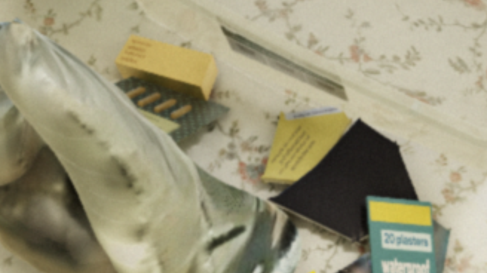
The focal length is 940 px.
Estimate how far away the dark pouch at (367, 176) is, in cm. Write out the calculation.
Physical size ≈ 13.5 cm
Edges: (315, 223), (399, 149)
Size in pixels = √((399 - 315)² + (223 - 149)²) = 112 px
Depth = focal length · physical size / size in pixels = 940 · 13.5 / 112 = 113.3 cm
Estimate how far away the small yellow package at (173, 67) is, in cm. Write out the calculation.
Physical size ≈ 11.9 cm
Edges: (120, 53), (215, 79)
Size in pixels = √((215 - 120)² + (79 - 53)²) = 98 px
Depth = focal length · physical size / size in pixels = 940 · 11.9 / 98 = 114.1 cm
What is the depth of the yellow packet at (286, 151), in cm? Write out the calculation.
Physical size ≈ 12.3 cm
Edges: (261, 180), (327, 106)
Size in pixels = √((327 - 261)² + (180 - 106)²) = 99 px
Depth = focal length · physical size / size in pixels = 940 · 12.3 / 99 = 116.8 cm
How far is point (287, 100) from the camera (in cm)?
118.5
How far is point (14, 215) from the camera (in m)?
0.987
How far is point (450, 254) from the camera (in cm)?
111.0
